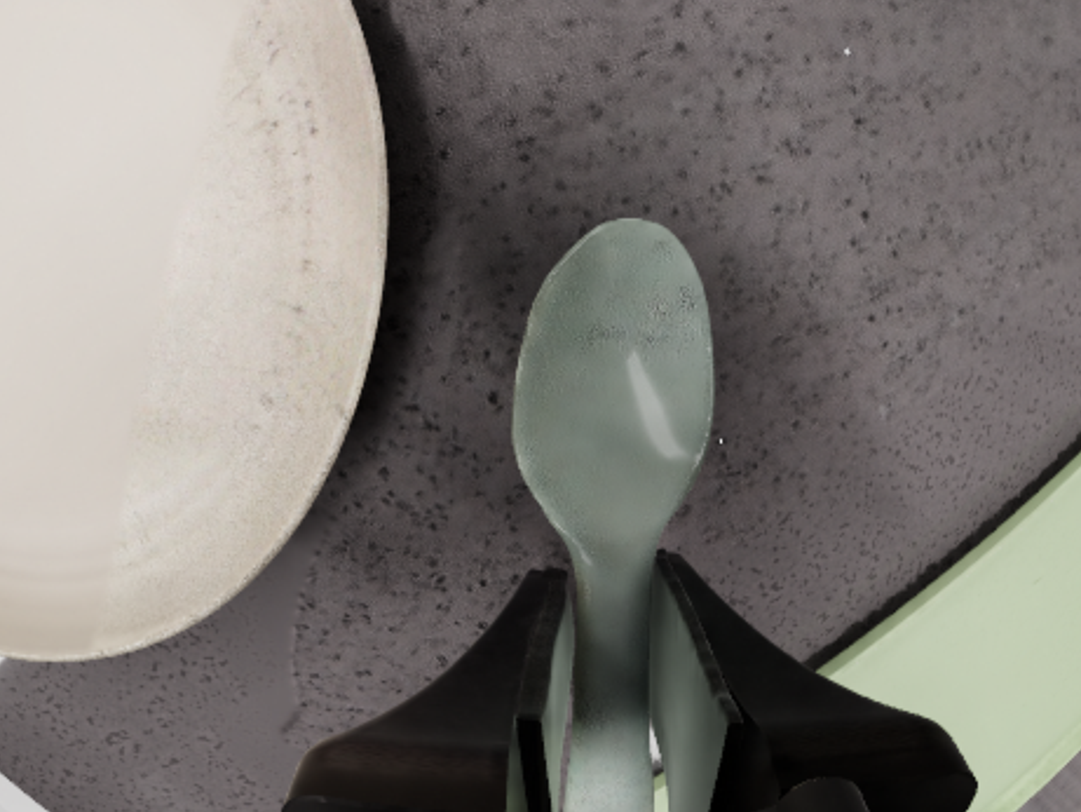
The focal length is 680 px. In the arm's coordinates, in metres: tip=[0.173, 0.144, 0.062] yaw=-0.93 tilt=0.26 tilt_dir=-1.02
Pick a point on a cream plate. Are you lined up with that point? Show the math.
Cream plate: at (132, 341)
Where the gripper would land: (541, 491)
Error right in the image ≈ -0.100 m
Error up in the image ≈ 0.050 m
Image right, in the arm's axes = (cos(yaw), sin(yaw)) = (cos(-0.93), sin(-0.93)) = (0.598, -0.802)
Image up, in the arm's axes = (-sin(yaw), cos(yaw)) = (0.802, 0.598)
Move = error right × image right + error up × image up = -0.100 × (0.598, -0.802) + 0.050 × (0.802, 0.598) = (-0.020, 0.110) m
Goal = tip + move = (0.173, 0.144) + (-0.020, 0.110) = (0.153, 0.254) m
Distance to move = √((-0.020)² + 0.110²) = 0.112 m
Lined up (within 0.02 m)? 0.112 ≥ 0.02, so no
